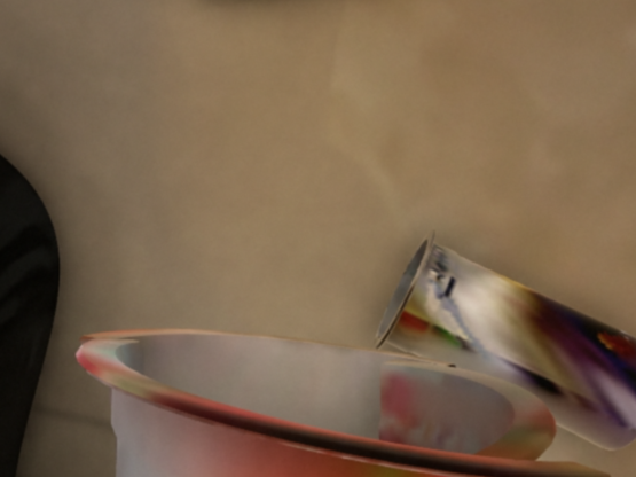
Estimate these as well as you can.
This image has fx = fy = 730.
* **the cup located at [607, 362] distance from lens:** 21.9 cm
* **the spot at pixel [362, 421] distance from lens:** 10.3 cm
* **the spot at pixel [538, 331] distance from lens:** 22.0 cm
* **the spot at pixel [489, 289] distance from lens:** 22.4 cm
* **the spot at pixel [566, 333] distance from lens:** 22.1 cm
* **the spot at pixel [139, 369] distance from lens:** 8.7 cm
